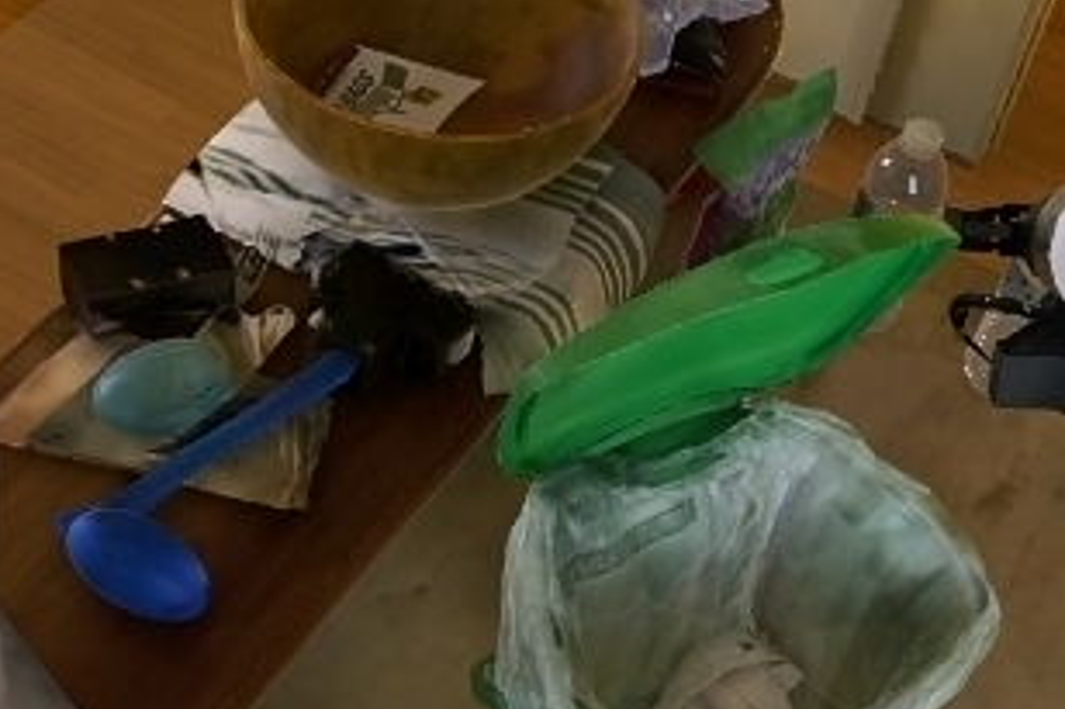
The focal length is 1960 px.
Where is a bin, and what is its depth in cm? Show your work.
Position in the image: (762, 316)
Endpoints: (498, 462), (957, 232)
Size in pixels = √((957 − 498)² + (462 − 232)²) = 513 px
Physical size ≈ 28.6 cm
Depth = focal length × physical size / size in pixels = 1960 × 28.6 / 513 = 109.3 cm
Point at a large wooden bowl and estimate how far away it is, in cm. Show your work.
Position in the image: (496, 84)
Endpoints: (238, 50), (645, 50)
Size in pixels = 645 − 238 = 407 px
Physical size ≈ 27.7 cm
Depth = focal length × physical size / size in pixels = 1960 × 27.7 / 407 = 133.4 cm
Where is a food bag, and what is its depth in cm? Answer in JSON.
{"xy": [772, 160], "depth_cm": 143.9}
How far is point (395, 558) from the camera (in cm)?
136.5
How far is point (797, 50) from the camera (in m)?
3.076
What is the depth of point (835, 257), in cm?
99.2
